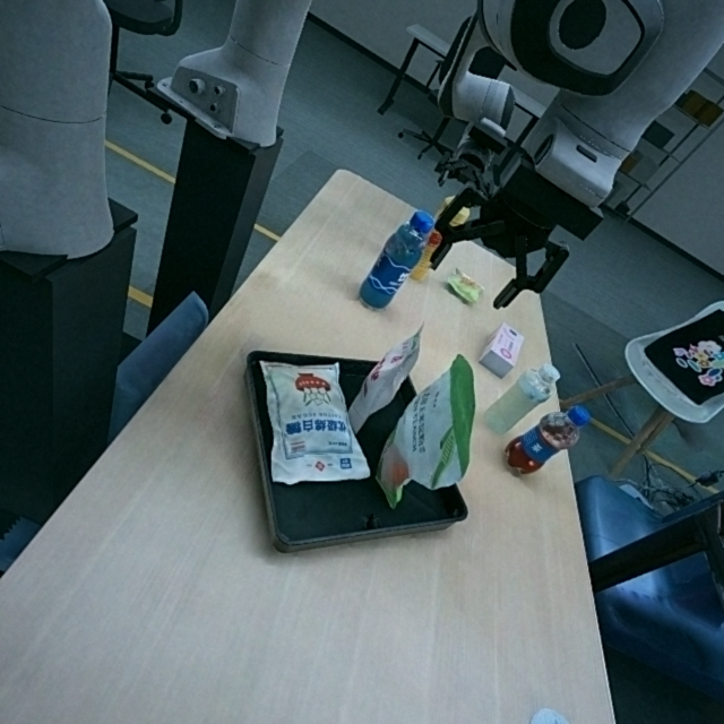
the green snack bag located at 463,282 distance to camera (m)	1.119
the large blue bottle located at 389,277 depth (m)	0.853
distance from the green snack bag located at 463,282 to the large blue bottle located at 389,277 (m)	0.334
viewer distance to the dark drink bottle located at 536,450 (m)	0.738
